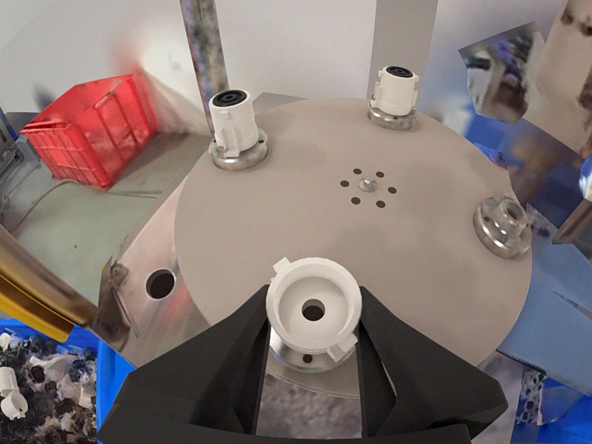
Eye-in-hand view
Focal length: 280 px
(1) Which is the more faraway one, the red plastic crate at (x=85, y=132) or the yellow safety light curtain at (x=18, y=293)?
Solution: The red plastic crate lies farther out.
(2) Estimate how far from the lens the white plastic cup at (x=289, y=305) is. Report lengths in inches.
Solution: Roughly 4.4 inches.
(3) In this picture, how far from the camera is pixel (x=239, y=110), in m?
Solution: About 0.197 metres from the camera.
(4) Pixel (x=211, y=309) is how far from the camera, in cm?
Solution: Roughly 15.6 centimetres.
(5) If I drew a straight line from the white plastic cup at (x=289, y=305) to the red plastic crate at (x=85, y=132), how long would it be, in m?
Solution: Roughly 1.538 metres.
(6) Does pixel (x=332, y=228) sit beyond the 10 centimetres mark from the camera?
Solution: Yes
